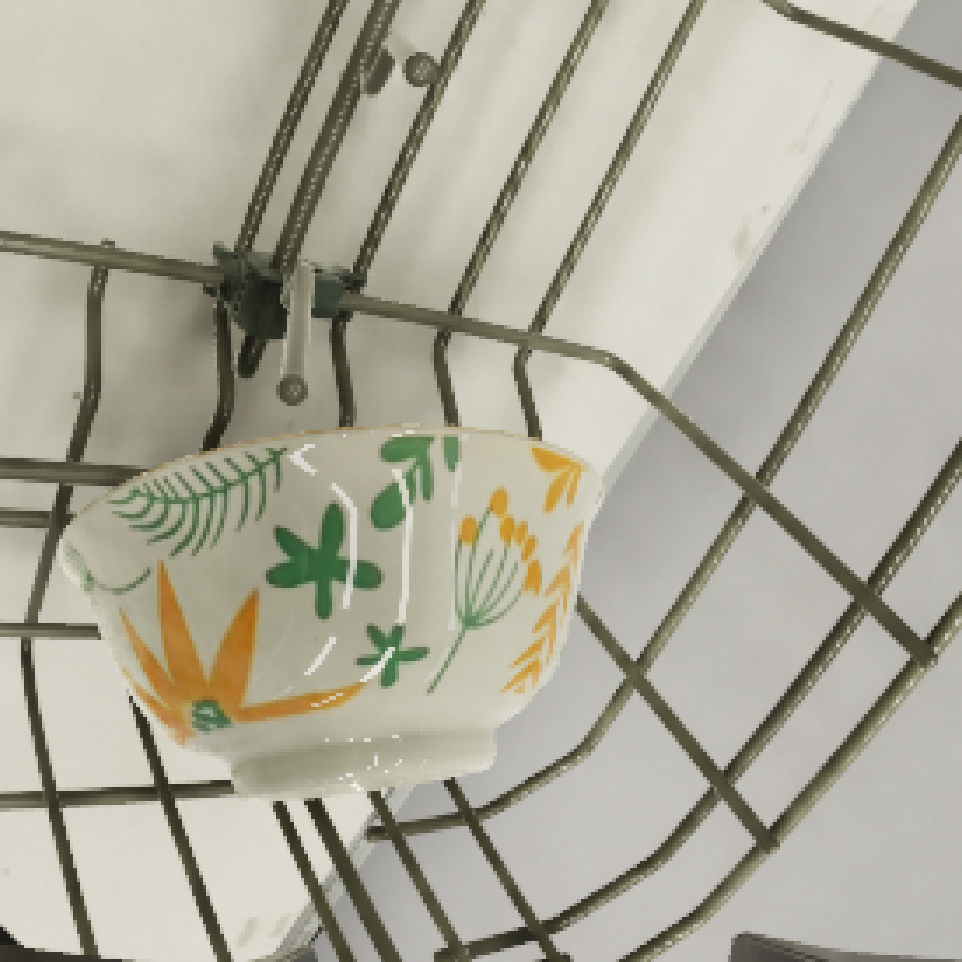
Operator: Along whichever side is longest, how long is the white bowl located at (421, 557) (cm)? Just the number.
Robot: 9
